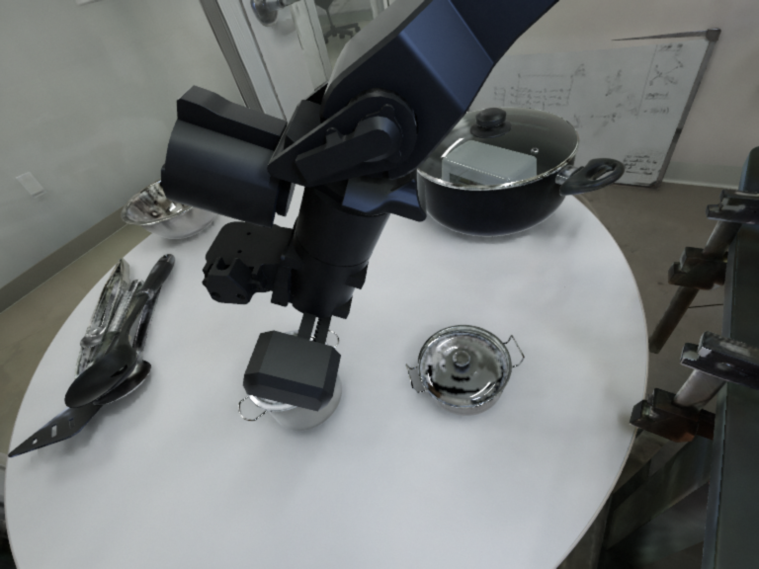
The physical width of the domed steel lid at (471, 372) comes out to 9.0 cm.
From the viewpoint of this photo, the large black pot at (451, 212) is 55.9 cm away.
